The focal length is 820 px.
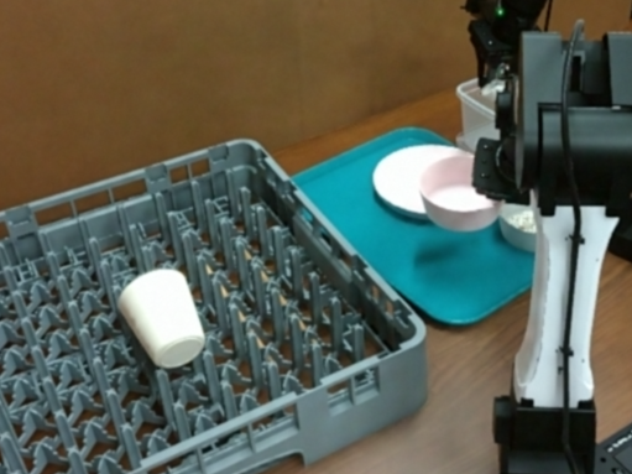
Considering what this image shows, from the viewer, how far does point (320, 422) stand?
34.37 inches

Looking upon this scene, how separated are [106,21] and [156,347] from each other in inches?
19.52

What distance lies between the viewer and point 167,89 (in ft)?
4.037

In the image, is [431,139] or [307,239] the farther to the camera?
[431,139]

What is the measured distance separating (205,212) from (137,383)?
265 millimetres

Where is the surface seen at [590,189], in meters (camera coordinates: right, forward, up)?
(0.211, 0.621, 0.036)

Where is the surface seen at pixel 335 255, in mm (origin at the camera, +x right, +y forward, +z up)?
(26, 1067, -24)

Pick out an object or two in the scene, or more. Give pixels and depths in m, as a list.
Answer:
- white cup [166,339]: 0.865 m
- grey dishwasher rack [293,435]: 0.862 m

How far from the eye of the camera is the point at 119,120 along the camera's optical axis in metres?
1.218

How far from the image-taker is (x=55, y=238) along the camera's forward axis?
116.1 cm

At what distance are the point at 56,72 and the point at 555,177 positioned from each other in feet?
2.560

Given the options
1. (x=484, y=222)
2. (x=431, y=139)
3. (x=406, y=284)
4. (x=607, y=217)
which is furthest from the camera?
(x=431, y=139)

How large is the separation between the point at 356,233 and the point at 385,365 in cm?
35.1

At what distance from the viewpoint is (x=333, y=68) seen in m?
1.364

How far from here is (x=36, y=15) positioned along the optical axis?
1082 millimetres

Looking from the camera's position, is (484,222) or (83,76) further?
(83,76)

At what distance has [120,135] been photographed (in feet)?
4.041

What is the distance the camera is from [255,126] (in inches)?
53.00
